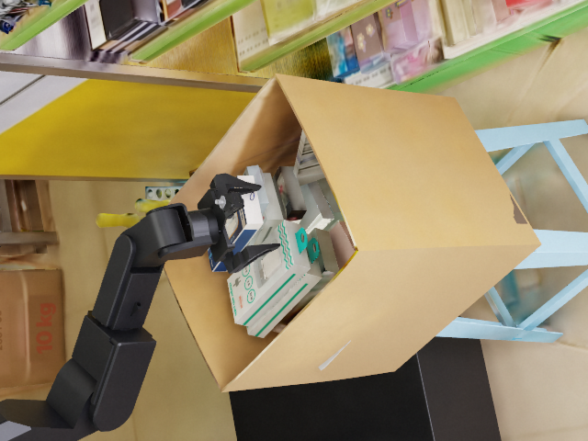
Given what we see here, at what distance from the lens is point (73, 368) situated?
198.6 centimetres

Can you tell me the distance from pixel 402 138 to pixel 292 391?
0.968 m

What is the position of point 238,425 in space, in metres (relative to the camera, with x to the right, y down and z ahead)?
(-0.130, 0.481, 2.904)

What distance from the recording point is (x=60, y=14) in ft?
6.738

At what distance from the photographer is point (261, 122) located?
196.1cm

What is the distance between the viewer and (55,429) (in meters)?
1.927

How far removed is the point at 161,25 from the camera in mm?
2244

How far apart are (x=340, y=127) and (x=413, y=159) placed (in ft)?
0.472

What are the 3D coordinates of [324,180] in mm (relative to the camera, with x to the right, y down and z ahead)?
(53, -69, 2146)

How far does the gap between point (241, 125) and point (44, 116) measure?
0.725 m

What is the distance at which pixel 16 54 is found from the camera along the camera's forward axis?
2.200 meters

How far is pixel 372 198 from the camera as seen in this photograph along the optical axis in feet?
5.961

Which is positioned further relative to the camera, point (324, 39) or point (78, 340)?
point (324, 39)

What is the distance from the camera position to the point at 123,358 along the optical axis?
1927 millimetres

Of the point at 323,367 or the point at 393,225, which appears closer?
the point at 393,225

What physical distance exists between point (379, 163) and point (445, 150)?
7.19 inches
